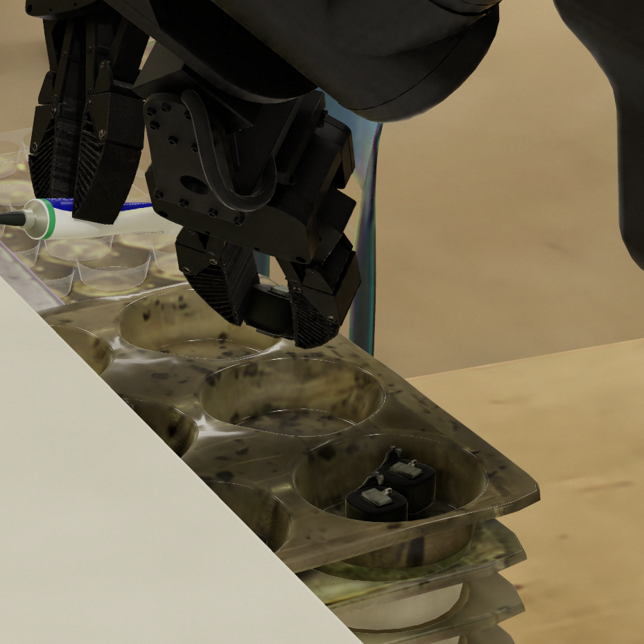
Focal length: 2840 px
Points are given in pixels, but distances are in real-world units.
Straight-line distance, pixel (251, 475) to pixel (306, 215): 0.31 m.
Of the two, pixel (46, 178) and pixel (299, 220), the farther is pixel (46, 178).
From the lens, pixel (311, 361) is about 1.68 m away.
